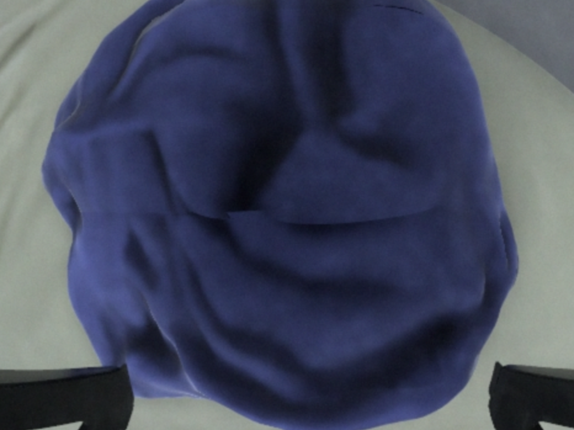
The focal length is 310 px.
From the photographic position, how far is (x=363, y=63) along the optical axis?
76 millimetres

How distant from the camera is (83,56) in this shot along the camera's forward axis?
0.525 ft

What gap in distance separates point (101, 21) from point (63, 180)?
0.13 metres

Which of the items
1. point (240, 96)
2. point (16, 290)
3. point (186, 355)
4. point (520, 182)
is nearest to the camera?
point (240, 96)

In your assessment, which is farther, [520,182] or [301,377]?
[520,182]

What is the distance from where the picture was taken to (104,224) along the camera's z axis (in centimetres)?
11.2

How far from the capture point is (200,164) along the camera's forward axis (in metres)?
0.07

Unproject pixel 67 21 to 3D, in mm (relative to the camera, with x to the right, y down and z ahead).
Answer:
(-171, -141, 160)

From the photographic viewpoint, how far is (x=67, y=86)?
162 millimetres

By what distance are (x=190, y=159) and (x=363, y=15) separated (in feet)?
0.21

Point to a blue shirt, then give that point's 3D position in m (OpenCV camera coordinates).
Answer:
(350,274), at (0.017, 0.016, 0.082)

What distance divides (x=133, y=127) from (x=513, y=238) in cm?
16.7

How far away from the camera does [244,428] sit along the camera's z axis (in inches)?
6.46

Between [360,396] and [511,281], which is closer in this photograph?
[360,396]

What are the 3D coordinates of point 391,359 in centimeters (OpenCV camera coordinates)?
(3.4, 4.9, 9.2)

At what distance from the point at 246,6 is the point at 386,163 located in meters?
0.06

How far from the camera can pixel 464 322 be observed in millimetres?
99

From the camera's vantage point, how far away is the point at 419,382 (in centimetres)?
8.6
